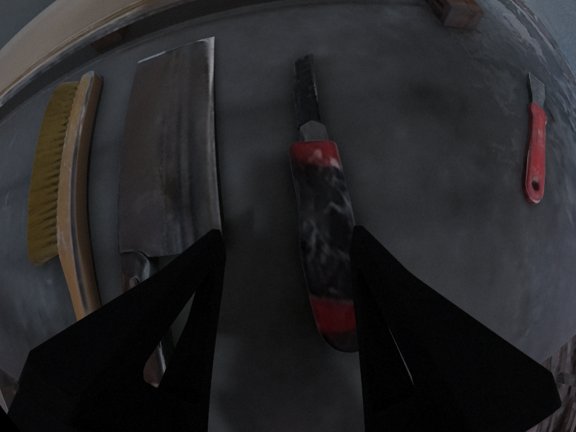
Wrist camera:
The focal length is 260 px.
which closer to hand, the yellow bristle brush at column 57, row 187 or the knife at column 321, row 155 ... The knife
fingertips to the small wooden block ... 31.0cm
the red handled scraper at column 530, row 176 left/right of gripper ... Right
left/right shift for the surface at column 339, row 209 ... 2.9cm to the right
